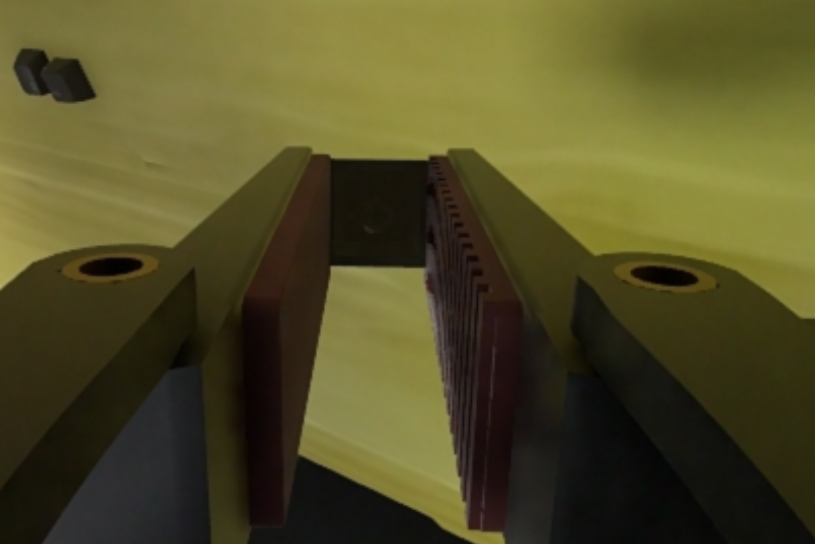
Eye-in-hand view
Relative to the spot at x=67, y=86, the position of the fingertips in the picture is lower.
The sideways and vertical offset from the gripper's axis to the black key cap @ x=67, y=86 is 5 inches to the left and 0 inches up.
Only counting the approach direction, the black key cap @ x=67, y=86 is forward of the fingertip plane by 8 inches.
